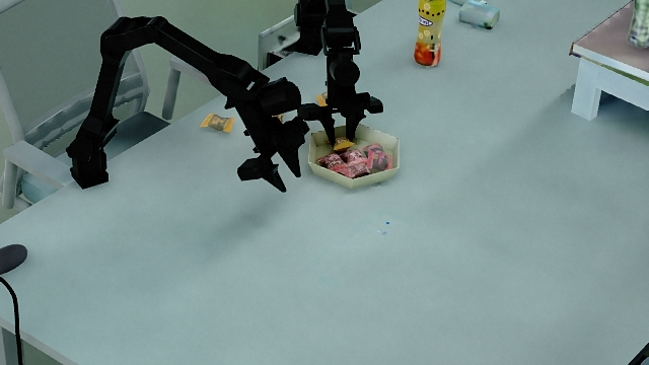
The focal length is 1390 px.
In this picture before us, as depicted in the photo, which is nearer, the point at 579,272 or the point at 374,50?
the point at 579,272

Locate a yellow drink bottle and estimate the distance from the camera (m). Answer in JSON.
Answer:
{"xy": [431, 15], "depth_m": 3.372}

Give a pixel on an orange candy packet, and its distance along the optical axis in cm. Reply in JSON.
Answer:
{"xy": [212, 118], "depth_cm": 318.7}

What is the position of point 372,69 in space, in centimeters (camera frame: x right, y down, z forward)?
(12.0, -28.1, 344.0)

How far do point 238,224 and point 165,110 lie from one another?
993 millimetres

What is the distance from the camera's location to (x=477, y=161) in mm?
3121

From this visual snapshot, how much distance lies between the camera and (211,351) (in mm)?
2569

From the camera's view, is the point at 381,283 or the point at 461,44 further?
the point at 461,44

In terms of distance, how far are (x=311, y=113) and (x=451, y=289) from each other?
0.544 m

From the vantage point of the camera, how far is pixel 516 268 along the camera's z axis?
2.809 m

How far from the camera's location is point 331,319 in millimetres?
2655

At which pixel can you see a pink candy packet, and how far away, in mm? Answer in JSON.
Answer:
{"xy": [351, 172], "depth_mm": 3018}

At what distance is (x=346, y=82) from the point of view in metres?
2.974

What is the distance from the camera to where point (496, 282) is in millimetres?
2768

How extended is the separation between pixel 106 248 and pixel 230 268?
25.8 centimetres

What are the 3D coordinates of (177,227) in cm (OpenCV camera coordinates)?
(-30.4, 9.4, 287.7)

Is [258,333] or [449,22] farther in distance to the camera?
[449,22]

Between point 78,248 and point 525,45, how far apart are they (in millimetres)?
1364

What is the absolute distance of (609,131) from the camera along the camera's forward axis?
324.7 centimetres

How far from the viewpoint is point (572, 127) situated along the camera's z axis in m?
3.256
